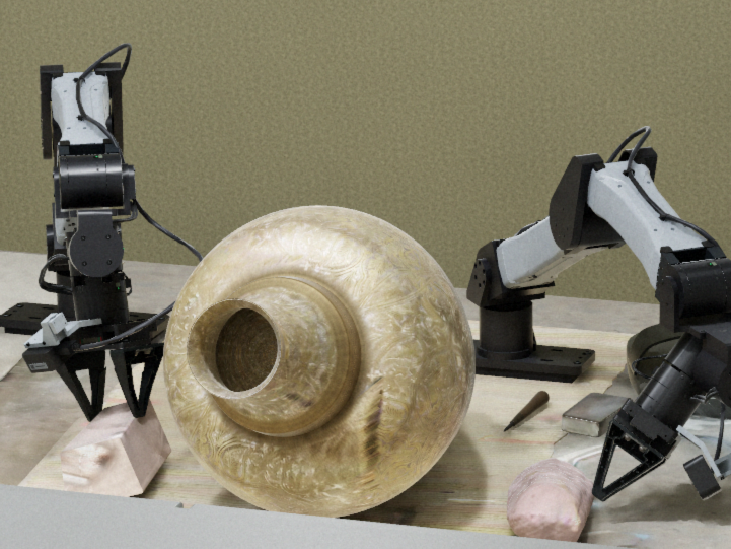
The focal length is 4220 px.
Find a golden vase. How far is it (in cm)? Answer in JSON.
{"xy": [266, 382], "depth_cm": 410.7}
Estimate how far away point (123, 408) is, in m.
4.540
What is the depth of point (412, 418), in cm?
425.3
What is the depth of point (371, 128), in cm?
519.9
